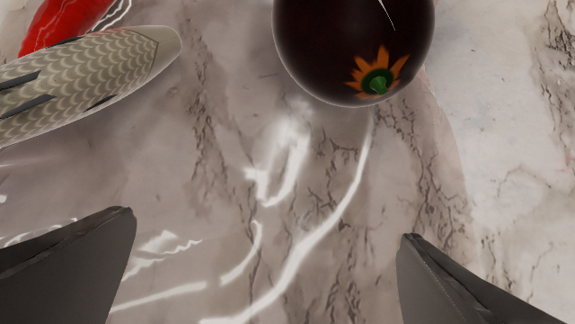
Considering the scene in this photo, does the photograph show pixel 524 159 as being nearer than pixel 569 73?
Yes

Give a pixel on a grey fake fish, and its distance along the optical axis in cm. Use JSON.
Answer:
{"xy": [83, 76], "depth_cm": 18.4}

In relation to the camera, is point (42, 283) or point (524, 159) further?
point (524, 159)

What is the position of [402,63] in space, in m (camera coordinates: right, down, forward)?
(0.048, -0.041, 0.196)

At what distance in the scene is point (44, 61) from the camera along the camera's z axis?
0.585ft

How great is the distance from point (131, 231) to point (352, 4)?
11.9 centimetres

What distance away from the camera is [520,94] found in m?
0.259

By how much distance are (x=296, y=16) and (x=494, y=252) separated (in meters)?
0.140

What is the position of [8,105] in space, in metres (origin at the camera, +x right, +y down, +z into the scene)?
(-0.099, -0.020, 0.166)

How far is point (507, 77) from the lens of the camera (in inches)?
10.36

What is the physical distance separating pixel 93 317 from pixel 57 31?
0.548 ft

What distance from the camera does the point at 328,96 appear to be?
21.2 centimetres

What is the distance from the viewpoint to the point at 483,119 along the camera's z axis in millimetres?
250

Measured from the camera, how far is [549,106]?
0.256 m

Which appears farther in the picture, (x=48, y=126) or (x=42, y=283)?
(x=48, y=126)

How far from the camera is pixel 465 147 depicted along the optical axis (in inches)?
9.55

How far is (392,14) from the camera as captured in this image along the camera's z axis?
0.187 m
